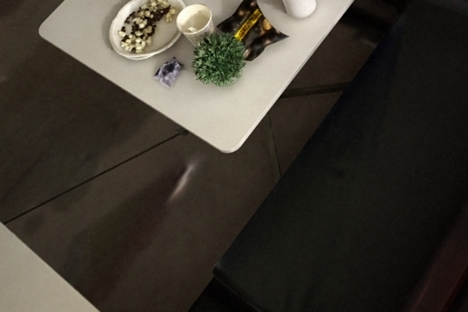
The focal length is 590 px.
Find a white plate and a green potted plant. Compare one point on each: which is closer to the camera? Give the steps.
White plate: at (169, 31), depth ≈ 155.8 cm
Green potted plant: at (216, 53), depth ≈ 132.4 cm
Comparison: 132.4 < 155.8
Closer to the camera: green potted plant
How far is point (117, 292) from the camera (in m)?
2.006
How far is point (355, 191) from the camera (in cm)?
145.0
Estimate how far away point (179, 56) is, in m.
1.509
